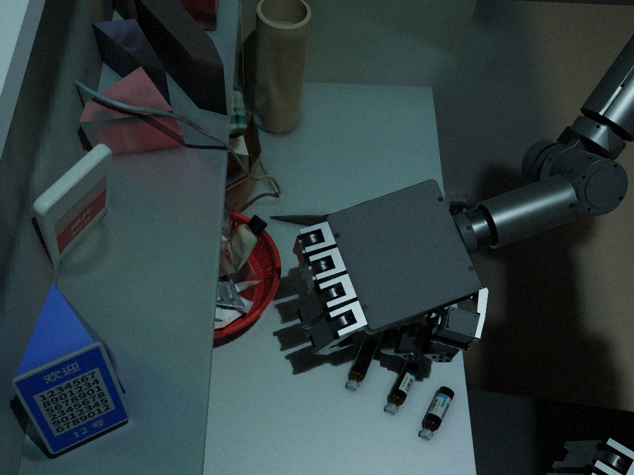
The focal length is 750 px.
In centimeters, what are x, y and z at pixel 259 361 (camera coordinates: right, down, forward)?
(-6.7, 14.4, 87.3)

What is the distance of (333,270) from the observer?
0.732 meters

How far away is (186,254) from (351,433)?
286 millimetres

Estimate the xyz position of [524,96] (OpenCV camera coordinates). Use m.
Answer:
(0.618, -0.422, 2.243)

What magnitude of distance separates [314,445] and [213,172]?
1.040 ft

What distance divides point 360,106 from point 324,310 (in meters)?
0.447

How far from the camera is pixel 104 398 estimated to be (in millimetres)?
576

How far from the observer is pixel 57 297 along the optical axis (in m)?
0.545

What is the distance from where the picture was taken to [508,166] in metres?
2.095

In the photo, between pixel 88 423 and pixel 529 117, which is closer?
pixel 88 423

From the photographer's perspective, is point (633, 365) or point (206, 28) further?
point (633, 365)

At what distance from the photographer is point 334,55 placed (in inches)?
42.08

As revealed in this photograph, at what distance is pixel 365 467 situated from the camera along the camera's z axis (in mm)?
814

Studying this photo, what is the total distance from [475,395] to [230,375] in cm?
58.4

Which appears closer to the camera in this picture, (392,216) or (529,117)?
(392,216)

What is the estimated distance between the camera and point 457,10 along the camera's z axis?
100.2cm

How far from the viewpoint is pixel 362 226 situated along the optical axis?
2.455 feet
